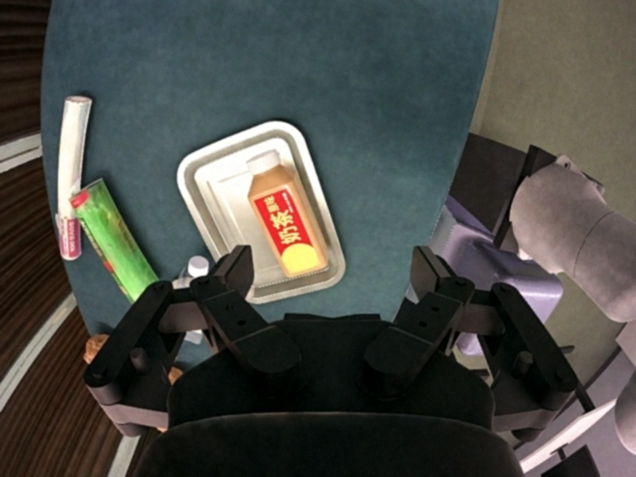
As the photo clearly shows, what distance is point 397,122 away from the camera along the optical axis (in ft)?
1.069

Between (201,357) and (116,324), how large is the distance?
0.213 meters

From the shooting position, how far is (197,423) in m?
0.030

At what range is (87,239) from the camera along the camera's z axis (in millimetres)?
407

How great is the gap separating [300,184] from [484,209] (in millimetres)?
316

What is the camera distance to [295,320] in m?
0.086

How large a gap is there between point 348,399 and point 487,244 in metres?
0.588

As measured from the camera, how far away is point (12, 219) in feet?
1.069

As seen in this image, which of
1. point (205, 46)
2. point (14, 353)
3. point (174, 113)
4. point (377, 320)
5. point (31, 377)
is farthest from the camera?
point (31, 377)

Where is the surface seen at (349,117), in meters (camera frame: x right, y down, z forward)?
(0.038, -0.147, 0.325)

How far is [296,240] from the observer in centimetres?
33.8

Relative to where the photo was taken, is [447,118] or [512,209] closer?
[447,118]

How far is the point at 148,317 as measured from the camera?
0.082 m

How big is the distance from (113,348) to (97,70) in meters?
0.431

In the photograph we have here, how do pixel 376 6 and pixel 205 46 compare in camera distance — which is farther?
pixel 205 46

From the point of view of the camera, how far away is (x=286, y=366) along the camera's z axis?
57mm

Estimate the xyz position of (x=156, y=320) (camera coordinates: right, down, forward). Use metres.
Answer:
(-0.056, 0.028, 0.085)

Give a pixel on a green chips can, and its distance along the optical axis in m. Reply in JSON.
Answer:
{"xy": [129, 280], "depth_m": 0.369}
